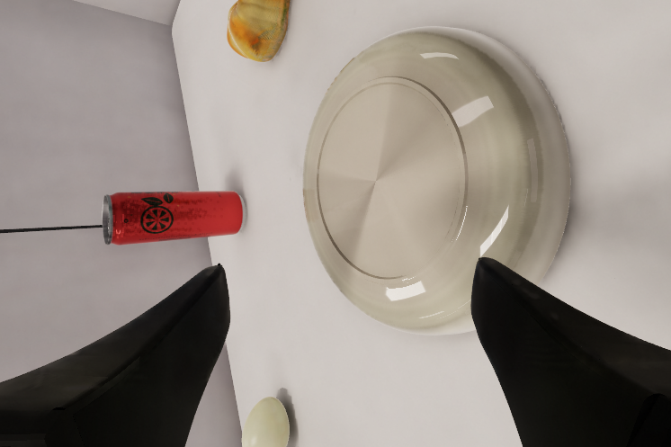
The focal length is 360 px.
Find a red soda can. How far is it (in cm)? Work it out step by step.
Pixel: (145, 225)
Opposite edges: (173, 191), (174, 239)
Apparent span = √((174 - 173)² + (239 - 191)²) = 48 px
Real span ≈ 5.5 cm
Distance = focal length × real span / apparent span = 360 × 5.5 / 48 = 41.2 cm
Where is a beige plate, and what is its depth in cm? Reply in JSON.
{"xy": [378, 168], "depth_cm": 23.6}
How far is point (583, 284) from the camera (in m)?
0.18
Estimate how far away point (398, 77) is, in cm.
22.0
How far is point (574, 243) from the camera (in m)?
0.18
